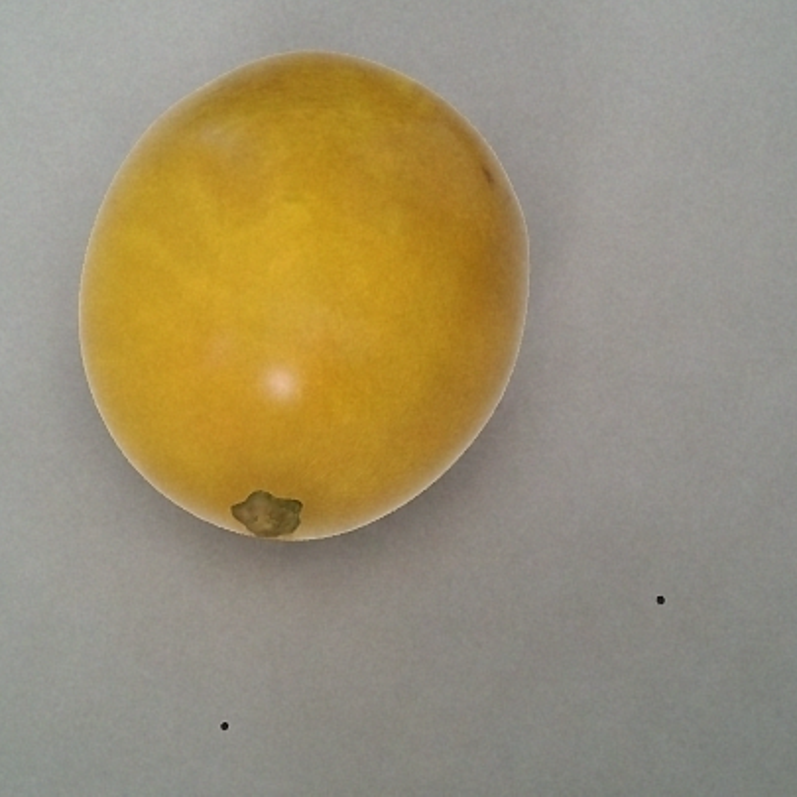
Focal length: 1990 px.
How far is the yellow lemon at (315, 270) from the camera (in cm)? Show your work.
Physical size ≈ 6.1 cm
Endpoints: (194, 515), (412, 78)
Apparent size = √((412 - 194)² + (515 - 78)²) = 488 px
Depth = focal length · physical size / apparent size = 1990 · 6.1 / 488 = 24.9 cm
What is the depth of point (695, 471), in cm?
28.1
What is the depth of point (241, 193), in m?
0.23
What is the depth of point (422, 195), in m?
0.24
